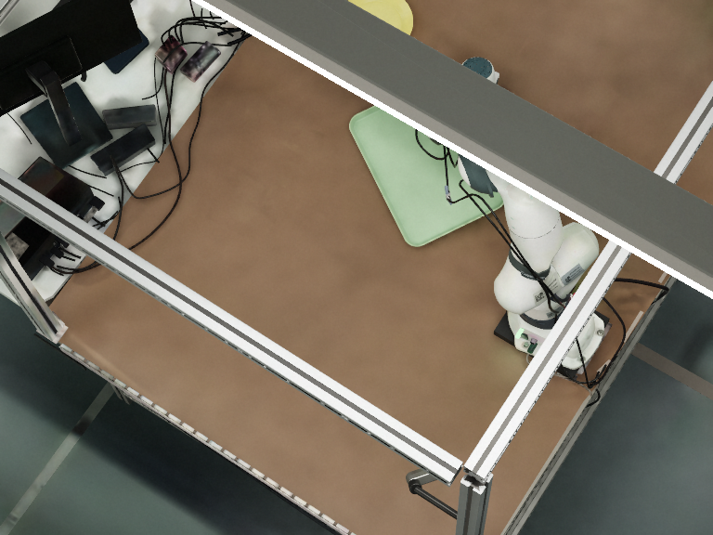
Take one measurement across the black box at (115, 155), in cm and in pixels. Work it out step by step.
True size ≈ 15.7 cm
Edges: (96, 167), (151, 133)
Size in pixels = √((151 - 96)² + (167 - 133)²) = 65 px
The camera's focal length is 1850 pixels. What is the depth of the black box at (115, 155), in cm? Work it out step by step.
Depth = focal length × true size / size in pixels = 1850 × 15.7 / 65 = 446.8 cm
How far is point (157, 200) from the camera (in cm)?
450.7
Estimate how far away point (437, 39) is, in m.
4.62
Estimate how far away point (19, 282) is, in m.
4.01
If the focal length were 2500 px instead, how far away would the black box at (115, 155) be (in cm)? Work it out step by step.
Depth = focal length × true size / size in pixels = 2500 × 15.7 / 65 = 603.8 cm
